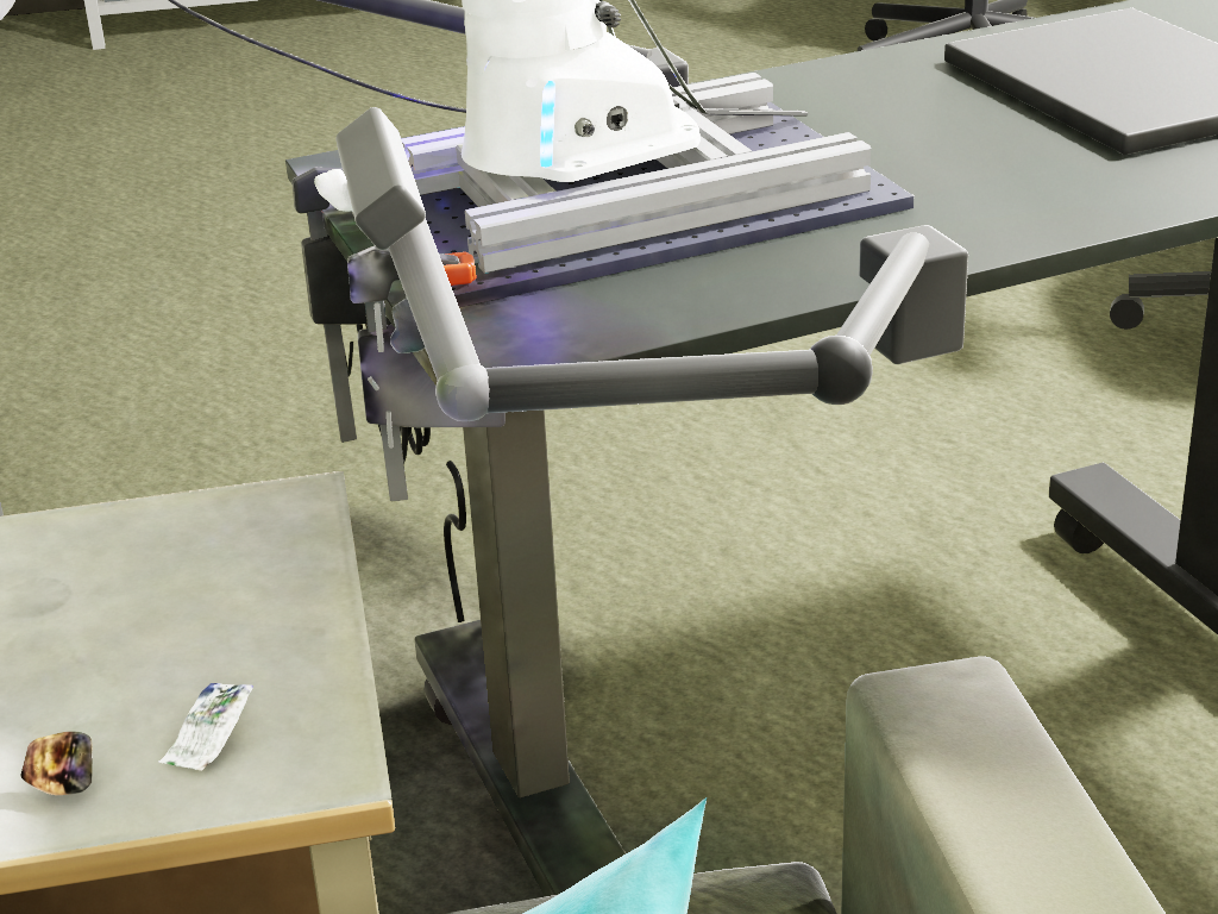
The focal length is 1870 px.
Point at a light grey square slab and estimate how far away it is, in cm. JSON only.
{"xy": [1163, 76], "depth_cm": 194.4}
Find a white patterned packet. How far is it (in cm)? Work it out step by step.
Pixel: (200, 745)
Edge pixels: (184, 766), (232, 685)
Span in the image = √((232 − 184)² + (766 − 685)²) = 94 px
Actual span ≈ 8.0 cm
Distance = focal length × actual span ÷ span in the image = 1870 × 8.0 ÷ 94 = 159.1 cm
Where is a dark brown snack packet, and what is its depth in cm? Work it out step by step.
Pixel: (74, 762)
Edge pixels: (23, 762), (92, 762)
Span in the image = 92 − 23 = 69 px
Actual span ≈ 5.7 cm
Distance = focal length × actual span ÷ span in the image = 1870 × 5.7 ÷ 69 = 154.5 cm
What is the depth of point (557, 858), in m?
1.93
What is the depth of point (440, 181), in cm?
179.8
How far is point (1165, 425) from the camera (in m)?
2.89
